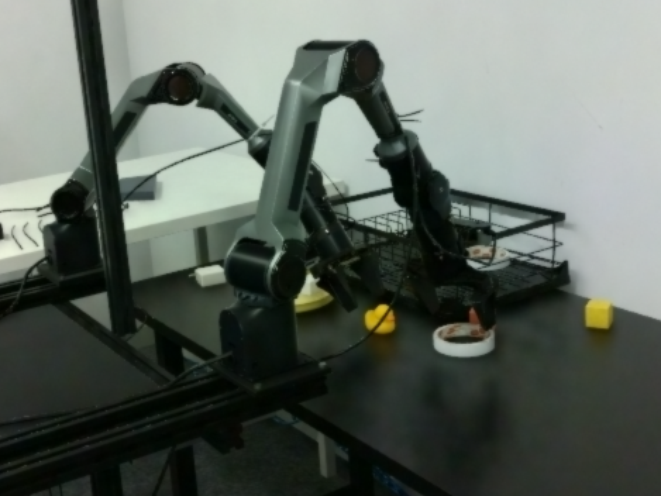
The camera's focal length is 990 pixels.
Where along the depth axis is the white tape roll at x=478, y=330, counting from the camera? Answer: 1.59 m
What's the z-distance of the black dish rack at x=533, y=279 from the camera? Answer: 1.81 m
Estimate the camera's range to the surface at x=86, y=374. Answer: 1.36 m
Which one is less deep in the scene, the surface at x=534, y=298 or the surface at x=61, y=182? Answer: the surface at x=534, y=298
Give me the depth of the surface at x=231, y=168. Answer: 2.54 m
